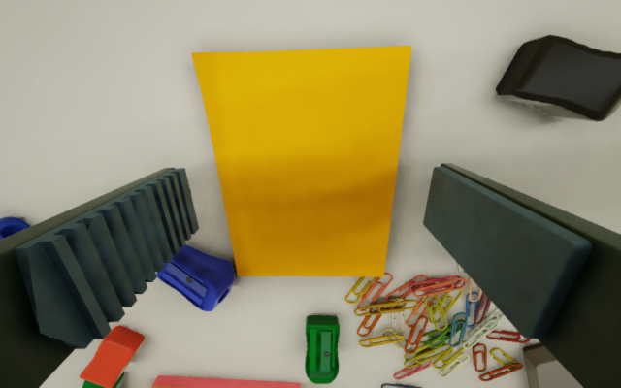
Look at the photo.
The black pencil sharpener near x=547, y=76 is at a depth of 7.7 cm.
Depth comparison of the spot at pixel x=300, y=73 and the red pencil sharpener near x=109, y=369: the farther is the red pencil sharpener near x=109, y=369.
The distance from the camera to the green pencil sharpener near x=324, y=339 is 13.0 cm.
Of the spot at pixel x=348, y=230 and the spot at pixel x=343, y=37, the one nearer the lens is the spot at pixel x=343, y=37.
